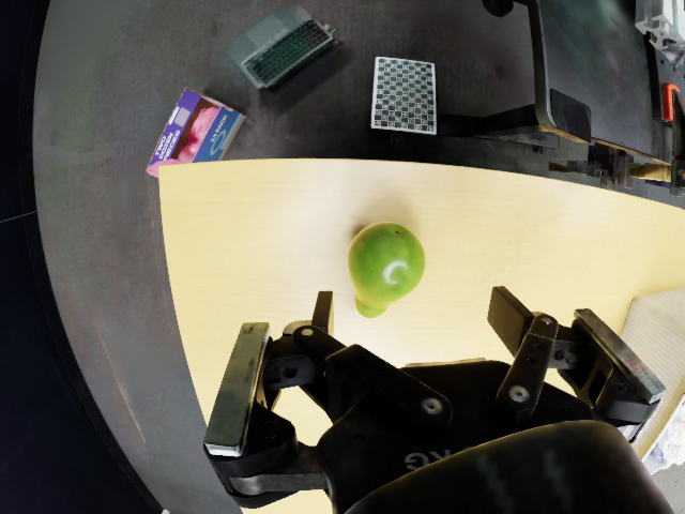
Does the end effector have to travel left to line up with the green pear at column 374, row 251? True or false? true
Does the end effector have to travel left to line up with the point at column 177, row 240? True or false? true
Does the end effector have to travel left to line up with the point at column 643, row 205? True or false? false
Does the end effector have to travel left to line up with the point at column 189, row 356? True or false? true
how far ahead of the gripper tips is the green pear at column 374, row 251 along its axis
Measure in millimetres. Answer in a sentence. Projected onto the approach axis, the distance from the fingertips to the green pear at column 374, row 251 comes to 68 millimetres.
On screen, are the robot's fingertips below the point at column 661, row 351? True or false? False.
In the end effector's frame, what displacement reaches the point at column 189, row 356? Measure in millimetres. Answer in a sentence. The fingertips will meet the point at column 189, row 356 after a gripper-frame move of 232 millimetres left, 150 millimetres down and 121 millimetres forward.
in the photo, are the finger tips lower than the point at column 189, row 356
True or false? False.
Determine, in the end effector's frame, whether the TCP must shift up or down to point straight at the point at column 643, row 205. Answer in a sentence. For pointing at the point at column 643, row 205, the required vertical shift in the gripper frame is up.
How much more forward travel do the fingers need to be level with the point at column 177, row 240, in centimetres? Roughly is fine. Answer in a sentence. Looking down the gripper's axis, the fingertips are behind the point at column 177, row 240 by 12 centimetres.
